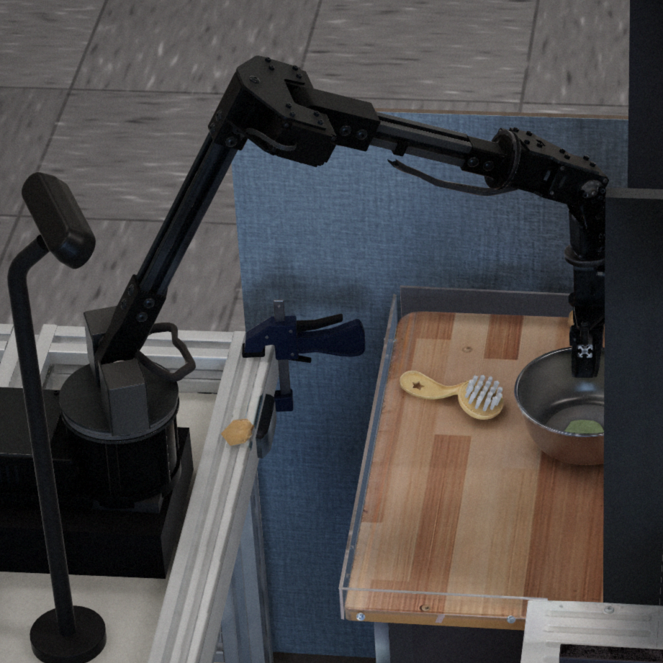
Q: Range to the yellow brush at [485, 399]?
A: Approximately 7.7 ft.
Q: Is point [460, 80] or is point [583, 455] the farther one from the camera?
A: Probably point [460, 80].
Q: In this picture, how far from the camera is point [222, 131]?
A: Close to 7.0 ft.
